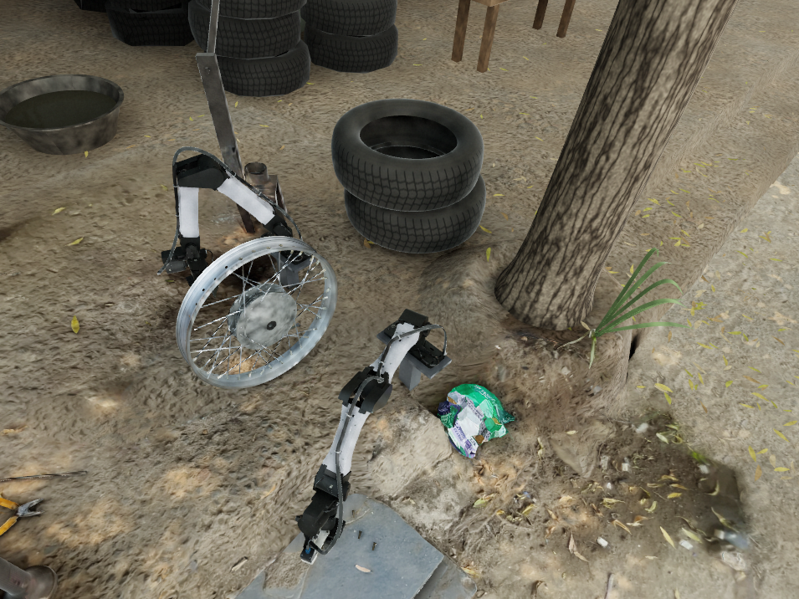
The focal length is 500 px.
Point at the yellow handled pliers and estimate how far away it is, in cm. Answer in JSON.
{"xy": [15, 506], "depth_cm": 127.2}
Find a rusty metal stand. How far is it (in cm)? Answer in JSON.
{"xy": [226, 134], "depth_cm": 178.9}
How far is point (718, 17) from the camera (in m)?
1.047
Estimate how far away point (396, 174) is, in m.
1.735
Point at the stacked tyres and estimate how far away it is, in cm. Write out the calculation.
Pixel: (386, 147)
Endpoints: (404, 98), (413, 253)
Size in pixels = √((413 - 404)² + (253 - 98)²) = 155 px
Physical size ≈ 65.1 cm
Depth = focal length · physical size / size in pixels = 500 · 65.1 / 155 = 210.0 cm
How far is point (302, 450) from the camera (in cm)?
143.6
